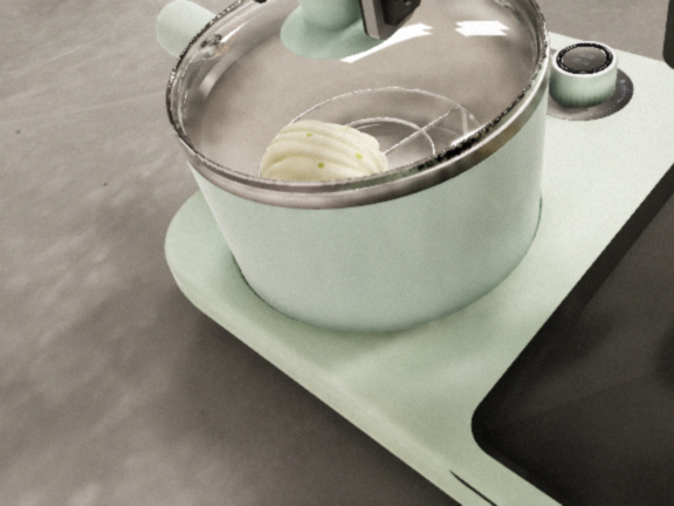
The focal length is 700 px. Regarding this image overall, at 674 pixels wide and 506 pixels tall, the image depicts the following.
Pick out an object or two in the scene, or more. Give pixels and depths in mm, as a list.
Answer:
- light green pot (392, 282): 278 mm

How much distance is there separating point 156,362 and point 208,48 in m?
0.179

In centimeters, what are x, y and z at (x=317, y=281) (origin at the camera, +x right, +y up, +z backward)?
(-0.8, -1.2, -28.3)

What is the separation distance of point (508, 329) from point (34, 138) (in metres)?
0.426

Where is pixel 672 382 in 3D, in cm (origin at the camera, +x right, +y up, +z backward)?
(13.0, -5.0, -27.7)

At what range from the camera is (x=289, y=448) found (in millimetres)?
338

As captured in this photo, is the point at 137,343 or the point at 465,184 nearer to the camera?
the point at 465,184

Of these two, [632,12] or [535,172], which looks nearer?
[535,172]

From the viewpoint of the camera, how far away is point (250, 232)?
0.907 feet

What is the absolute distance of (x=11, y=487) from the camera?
1.153 ft

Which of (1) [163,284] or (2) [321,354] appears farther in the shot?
(1) [163,284]

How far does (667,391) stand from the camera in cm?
27.5

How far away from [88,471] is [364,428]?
0.502ft

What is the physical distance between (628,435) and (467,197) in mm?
108

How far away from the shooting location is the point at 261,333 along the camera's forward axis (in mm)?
316

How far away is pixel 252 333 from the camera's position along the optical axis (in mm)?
320

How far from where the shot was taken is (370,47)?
26.1 cm

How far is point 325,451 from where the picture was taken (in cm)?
33.4
